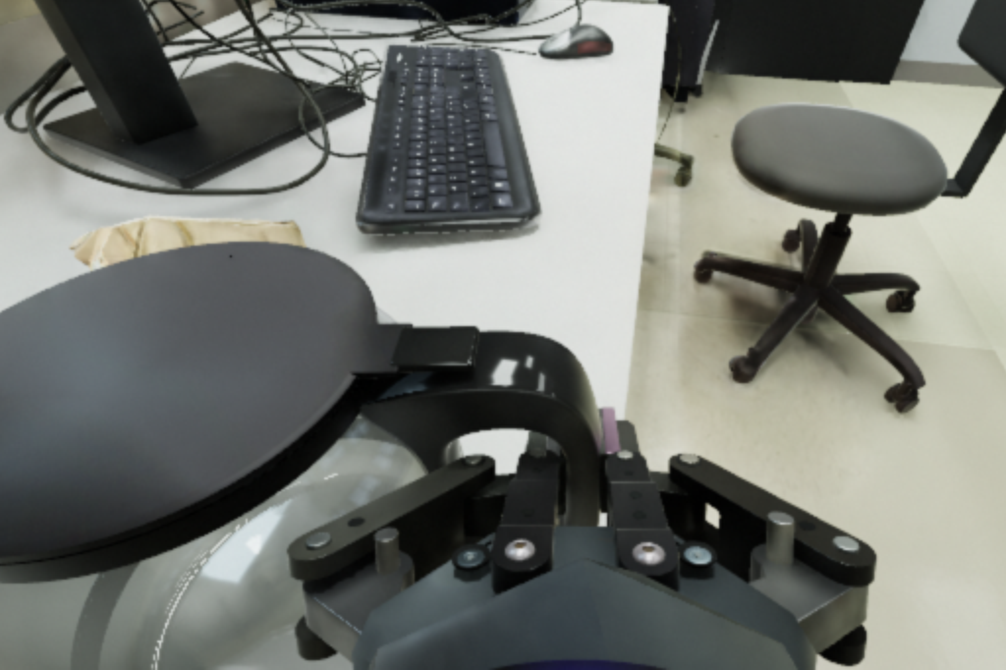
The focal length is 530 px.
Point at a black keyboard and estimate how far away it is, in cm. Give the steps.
Pixel: (466, 171)
Endpoints: (369, 140), (522, 135)
Size in pixels = √((522 - 369)² + (140 - 135)²) = 153 px
Physical size ≈ 16.0 cm
Distance = focal length × physical size / size in pixels = 530 × 16.0 / 153 = 55.4 cm
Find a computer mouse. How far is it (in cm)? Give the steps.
Pixel: (570, 50)
Endpoints: (538, 45), (610, 39)
Size in pixels = √((610 - 538)² + (45 - 39)²) = 72 px
Physical size ≈ 11.1 cm
Distance = focal length × physical size / size in pixels = 530 × 11.1 / 72 = 81.7 cm
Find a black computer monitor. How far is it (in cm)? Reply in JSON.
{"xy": [150, 95], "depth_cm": 54.0}
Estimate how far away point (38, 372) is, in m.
0.14
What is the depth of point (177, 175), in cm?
50.7
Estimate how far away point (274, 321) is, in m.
0.16
